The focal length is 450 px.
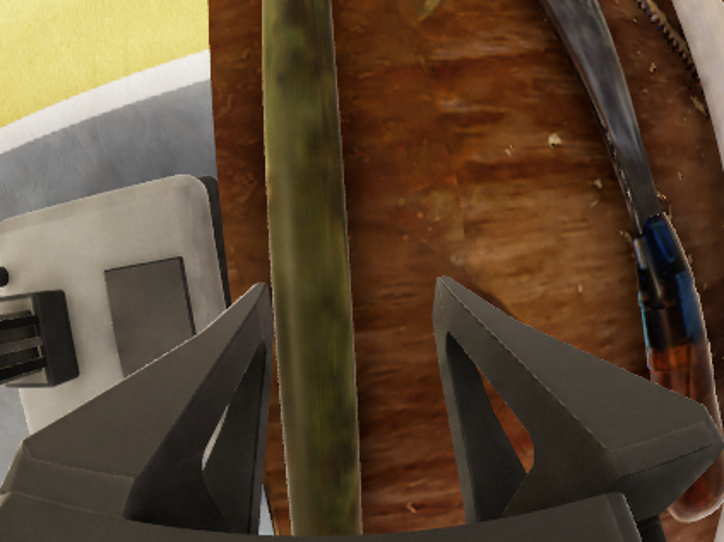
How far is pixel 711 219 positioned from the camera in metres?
0.16

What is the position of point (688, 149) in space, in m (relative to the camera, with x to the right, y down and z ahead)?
(0.150, -0.050, 0.162)

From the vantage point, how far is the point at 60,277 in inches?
25.93

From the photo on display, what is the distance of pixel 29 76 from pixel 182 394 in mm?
1235

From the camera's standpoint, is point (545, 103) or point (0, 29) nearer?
point (545, 103)

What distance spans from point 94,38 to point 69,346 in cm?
72.9

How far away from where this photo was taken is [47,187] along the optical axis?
84.8 centimetres

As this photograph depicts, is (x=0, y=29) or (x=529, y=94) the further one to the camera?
(x=0, y=29)

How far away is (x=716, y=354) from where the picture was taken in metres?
0.17

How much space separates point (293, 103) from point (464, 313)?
0.09 meters

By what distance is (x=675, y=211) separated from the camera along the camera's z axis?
162 mm

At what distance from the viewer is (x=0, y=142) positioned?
844mm

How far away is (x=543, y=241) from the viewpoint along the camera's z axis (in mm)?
163

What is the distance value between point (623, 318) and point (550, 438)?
137 millimetres

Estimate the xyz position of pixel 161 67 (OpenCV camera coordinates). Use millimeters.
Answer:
(-438, -439, 840)

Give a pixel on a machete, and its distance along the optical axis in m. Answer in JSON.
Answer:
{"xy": [670, 334], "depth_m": 0.143}

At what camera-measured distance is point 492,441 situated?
0.09 metres

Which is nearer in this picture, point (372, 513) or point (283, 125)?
point (283, 125)
